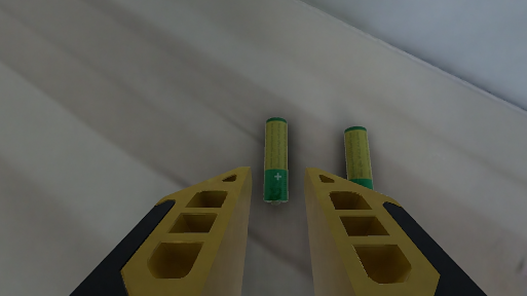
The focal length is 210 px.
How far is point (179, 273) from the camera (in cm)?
6.3
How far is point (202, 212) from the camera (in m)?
0.06
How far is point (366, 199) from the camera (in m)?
0.07
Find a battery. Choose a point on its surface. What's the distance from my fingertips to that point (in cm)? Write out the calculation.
Where the fingertips would meet: pixel (277, 174), depth ≈ 9.9 cm
Battery: pixel (273, 196), depth ≈ 11.1 cm
Ahead = object depth - fingertip depth = 11.1 - 9.9 = 1.2 cm
Right of the fingertips ≈ -0.2 cm
Down from the fingertips ≈ 1.4 cm
Total distance = √(ahead² + right² + down²) = √(1.2² + (-0.2)² + 1.4²) = 1.9 cm
